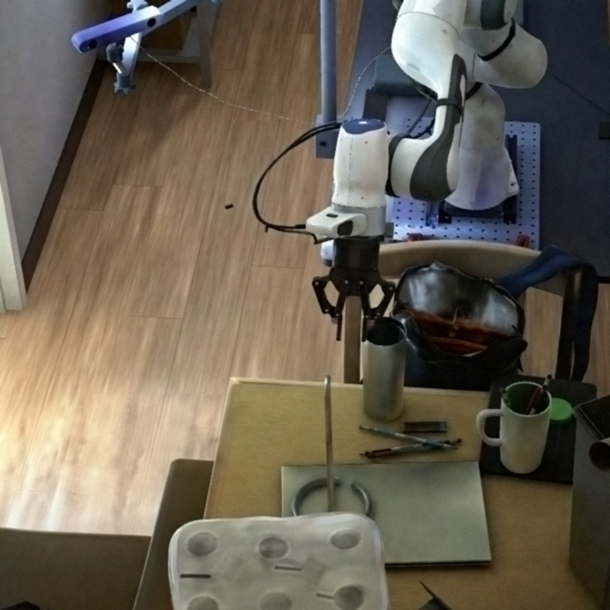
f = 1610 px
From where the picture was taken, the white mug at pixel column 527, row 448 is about 9 feet away.
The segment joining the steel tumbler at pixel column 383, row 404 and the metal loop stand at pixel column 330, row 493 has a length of 1 foot.
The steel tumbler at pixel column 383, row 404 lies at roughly 10 feet from the camera.
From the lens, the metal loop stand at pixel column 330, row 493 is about 9 feet away.
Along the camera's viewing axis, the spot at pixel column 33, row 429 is 13 feet out.
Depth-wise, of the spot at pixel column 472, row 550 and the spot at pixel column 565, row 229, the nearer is the spot at pixel column 472, row 550.
